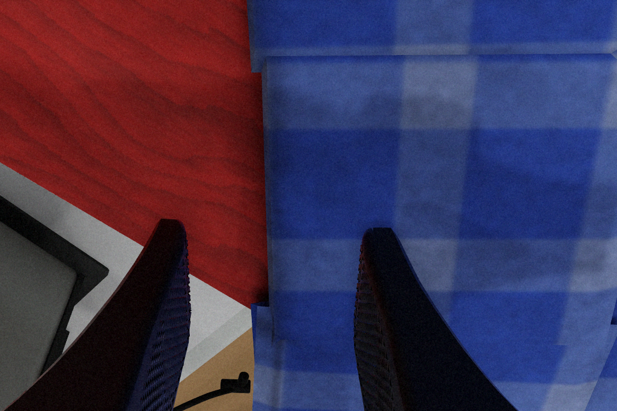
The spot at pixel [21, 160] sits on which side of the fingers, left or right?
left
Sideways move to line up with the spot at pixel [107, 3], please. (Unit: mm) Positive means right.
-31
How far should I advance the hand so its fingertips are level with the spot at pixel [107, 3]? (Unit: mm)
32
How far does the spot at pixel [560, 68] lie from the point of view of this shot? (Unit: mm)
150
By how much, and which way, is the spot at pixel [560, 68] off to the side of the gripper? (Unit: mm) Use signs: + is right.
56
How far in front of the tool tip does the spot at pixel [21, 160] sit along the approach axis, ignoring sideways offset? (Unit: mm)
29
